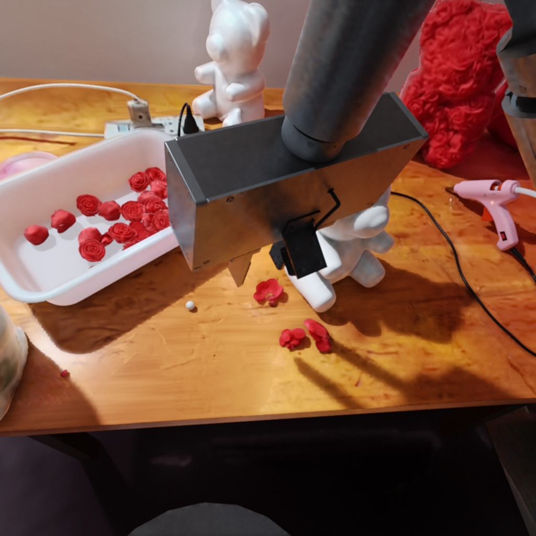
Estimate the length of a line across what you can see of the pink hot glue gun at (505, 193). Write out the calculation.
Physical span ≈ 7.0 cm
Edges: (483, 214), (518, 182)
Span in pixels = sqrt((518 - 483)^2 + (214 - 182)^2) = 47 px
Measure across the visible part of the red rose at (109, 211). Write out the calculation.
Physical span ≈ 3.0 cm
Edges: (109, 201), (109, 221)
Span in pixels = 221 - 201 = 20 px
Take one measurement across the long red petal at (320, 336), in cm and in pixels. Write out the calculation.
Physical span ≈ 4.5 cm
Edges: (311, 319), (328, 351)
Span in pixels = sqrt((328 - 311)^2 + (351 - 319)^2) = 36 px
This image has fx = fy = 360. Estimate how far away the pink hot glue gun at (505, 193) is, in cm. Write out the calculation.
Depth = focal length * physical span / span in pixels = 360 * 7.0 / 47 = 53.6 cm
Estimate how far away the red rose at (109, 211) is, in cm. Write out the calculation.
Depth = focal length * physical span / span in pixels = 360 * 3.0 / 20 = 54.0 cm
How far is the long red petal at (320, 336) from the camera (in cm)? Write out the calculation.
Depth = focal length * physical span / span in pixels = 360 * 4.5 / 36 = 45.0 cm
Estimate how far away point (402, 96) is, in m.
0.636
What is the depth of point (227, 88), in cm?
61.2
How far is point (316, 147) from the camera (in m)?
0.198
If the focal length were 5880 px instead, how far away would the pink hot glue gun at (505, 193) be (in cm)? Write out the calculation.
Depth = focal length * physical span / span in pixels = 5880 * 7.0 / 47 = 875.7 cm
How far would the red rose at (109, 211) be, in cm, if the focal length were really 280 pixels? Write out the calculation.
Depth = focal length * physical span / span in pixels = 280 * 3.0 / 20 = 42.0 cm
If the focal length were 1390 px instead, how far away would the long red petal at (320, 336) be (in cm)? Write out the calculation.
Depth = focal length * physical span / span in pixels = 1390 * 4.5 / 36 = 173.8 cm
